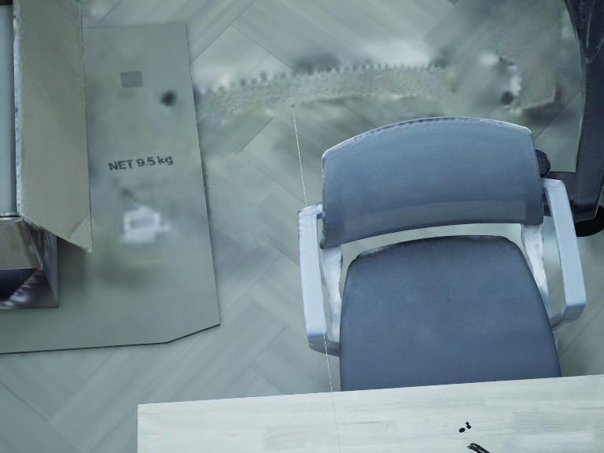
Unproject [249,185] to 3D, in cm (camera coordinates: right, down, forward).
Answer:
(-13.4, -10.6, 511.9)

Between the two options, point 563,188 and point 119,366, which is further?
point 119,366

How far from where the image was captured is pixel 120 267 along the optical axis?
5.022 m

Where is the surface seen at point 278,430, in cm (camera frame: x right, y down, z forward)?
(-4.9, 41.4, 405.5)

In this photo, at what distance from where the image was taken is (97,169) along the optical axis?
203.16 inches

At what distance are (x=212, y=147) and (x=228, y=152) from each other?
0.148ft

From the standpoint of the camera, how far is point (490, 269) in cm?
444.9

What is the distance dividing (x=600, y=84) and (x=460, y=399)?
1164 mm

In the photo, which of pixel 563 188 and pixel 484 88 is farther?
pixel 484 88

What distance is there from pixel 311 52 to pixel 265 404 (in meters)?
1.468

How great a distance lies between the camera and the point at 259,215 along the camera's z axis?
5.077 m

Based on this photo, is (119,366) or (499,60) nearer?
(119,366)

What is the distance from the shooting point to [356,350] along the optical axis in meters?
4.377

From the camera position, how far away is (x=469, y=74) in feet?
17.148

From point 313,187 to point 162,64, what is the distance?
1.815 feet

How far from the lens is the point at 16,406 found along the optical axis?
4.877 m

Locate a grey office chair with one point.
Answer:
(410, 298)

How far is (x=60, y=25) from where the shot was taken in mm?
4970
